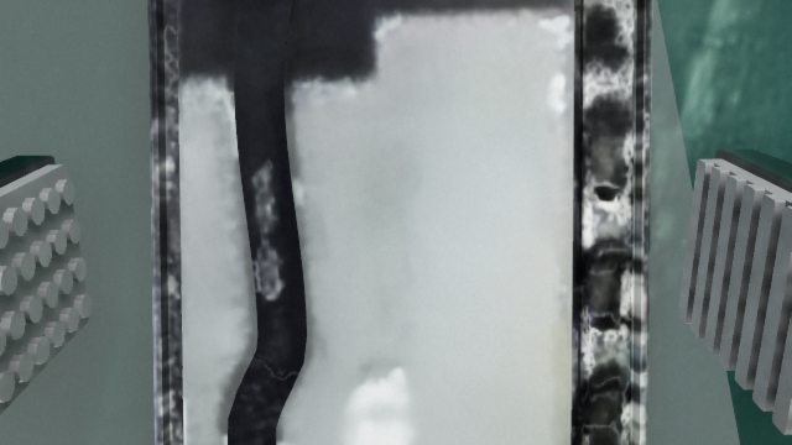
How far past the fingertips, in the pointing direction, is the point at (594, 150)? 6 millimeters.
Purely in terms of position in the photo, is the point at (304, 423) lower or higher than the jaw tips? Lower.
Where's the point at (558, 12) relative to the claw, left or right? Right.
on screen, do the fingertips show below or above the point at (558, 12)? Below.
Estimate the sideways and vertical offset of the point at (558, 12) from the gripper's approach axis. 26 millimeters to the right and 28 millimeters up.
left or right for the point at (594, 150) Right.
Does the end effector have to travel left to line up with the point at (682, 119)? No.
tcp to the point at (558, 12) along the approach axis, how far 11 millimeters.
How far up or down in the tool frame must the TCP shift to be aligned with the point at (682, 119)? 12 millimeters up.
